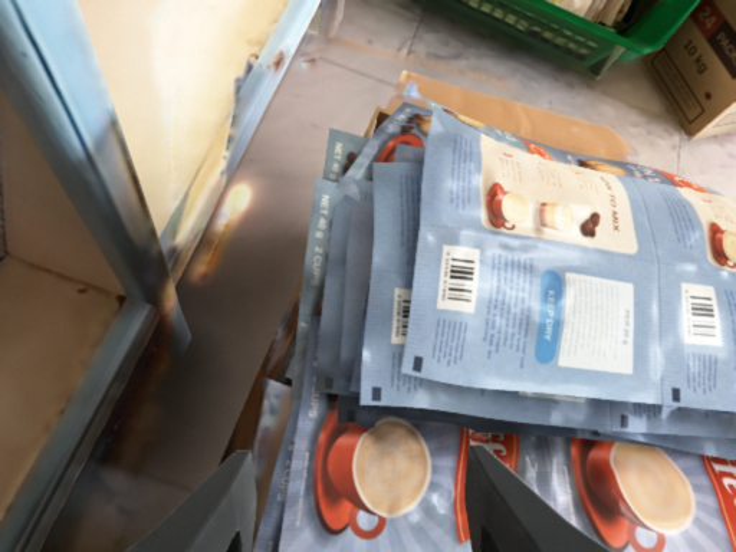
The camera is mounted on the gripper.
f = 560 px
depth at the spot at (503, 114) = 0.53 m
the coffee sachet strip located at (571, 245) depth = 0.27 m
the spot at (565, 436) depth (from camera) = 0.28 m
